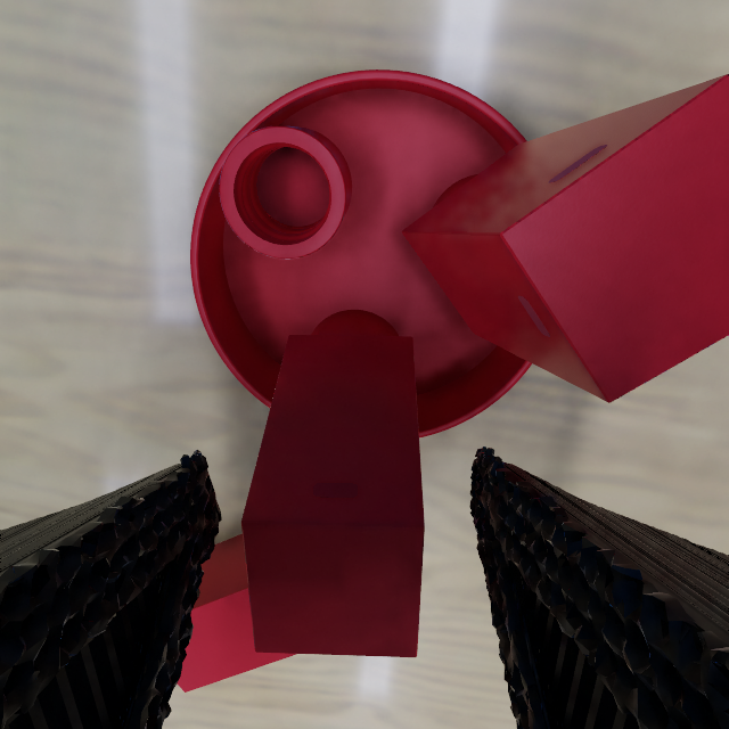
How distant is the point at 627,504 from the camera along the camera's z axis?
207mm

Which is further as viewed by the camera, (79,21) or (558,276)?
(79,21)

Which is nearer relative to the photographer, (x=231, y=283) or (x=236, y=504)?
(x=231, y=283)

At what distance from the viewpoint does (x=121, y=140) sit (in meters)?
0.162

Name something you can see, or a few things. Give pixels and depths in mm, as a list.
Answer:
- red leg [353,530]: 103 mm

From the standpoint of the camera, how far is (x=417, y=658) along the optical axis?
0.800 feet

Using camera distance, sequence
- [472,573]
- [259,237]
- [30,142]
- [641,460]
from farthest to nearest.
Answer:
[472,573] > [641,460] > [30,142] > [259,237]

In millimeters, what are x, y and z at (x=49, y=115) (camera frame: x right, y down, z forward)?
(-93, -74, 160)

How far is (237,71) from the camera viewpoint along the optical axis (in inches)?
6.07

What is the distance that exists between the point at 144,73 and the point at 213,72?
0.066ft

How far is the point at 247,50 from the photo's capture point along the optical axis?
15.2cm

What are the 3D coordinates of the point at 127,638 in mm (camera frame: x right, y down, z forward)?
(-35, 40, 80)

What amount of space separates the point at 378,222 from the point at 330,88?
1.67 inches

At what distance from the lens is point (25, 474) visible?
0.212 m

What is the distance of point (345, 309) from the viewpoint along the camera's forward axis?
176 mm

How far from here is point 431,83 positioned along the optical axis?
127mm

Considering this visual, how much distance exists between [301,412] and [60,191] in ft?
0.366
